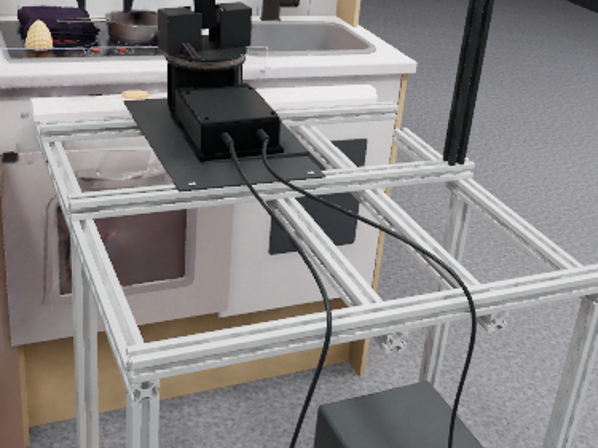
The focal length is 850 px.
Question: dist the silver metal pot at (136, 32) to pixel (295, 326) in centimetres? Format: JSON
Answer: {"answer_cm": 74.2}

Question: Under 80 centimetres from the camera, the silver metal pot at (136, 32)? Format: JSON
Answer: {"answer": false}

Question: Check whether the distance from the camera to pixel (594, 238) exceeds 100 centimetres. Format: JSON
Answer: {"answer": true}

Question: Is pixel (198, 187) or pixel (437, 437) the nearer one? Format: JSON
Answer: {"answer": "pixel (198, 187)"}

